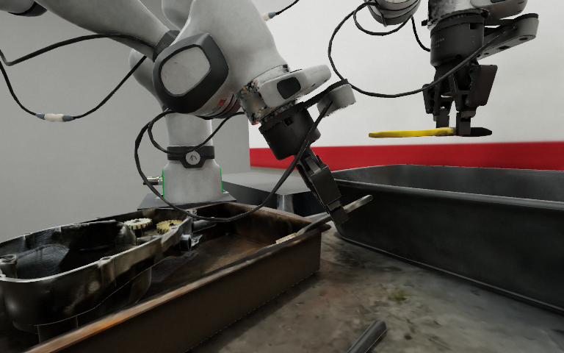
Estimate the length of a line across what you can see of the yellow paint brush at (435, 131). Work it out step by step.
Real size ≈ 21.2 cm
Edges: (368, 133), (491, 131)
Size in pixels = √((491 − 368)² + (133 − 131)²) = 123 px
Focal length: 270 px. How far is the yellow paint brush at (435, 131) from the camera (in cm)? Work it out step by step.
Distance = focal length × real size / size in pixels = 270 × 21.2 / 123 = 46.5 cm
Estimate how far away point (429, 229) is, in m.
0.389
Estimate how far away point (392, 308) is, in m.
0.318
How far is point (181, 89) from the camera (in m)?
0.346
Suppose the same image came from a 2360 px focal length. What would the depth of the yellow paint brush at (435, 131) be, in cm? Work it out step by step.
Distance = focal length × real size / size in pixels = 2360 × 21.2 / 123 = 406.8 cm
